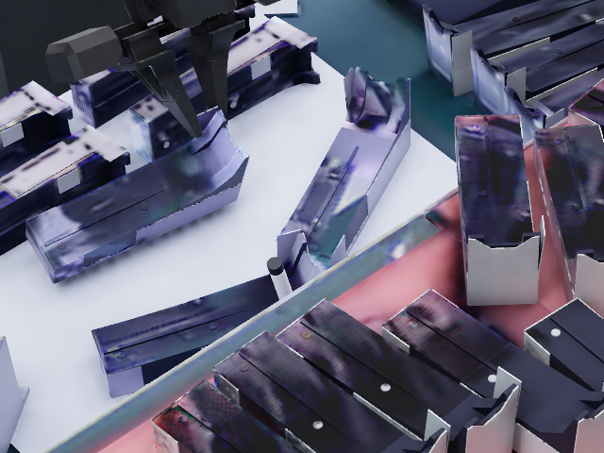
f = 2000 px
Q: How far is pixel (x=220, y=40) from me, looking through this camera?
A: 1.44 m
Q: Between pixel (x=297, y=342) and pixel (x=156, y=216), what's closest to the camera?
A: Pixel (x=297, y=342)
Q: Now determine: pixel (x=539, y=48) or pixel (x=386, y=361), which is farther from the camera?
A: Pixel (x=539, y=48)
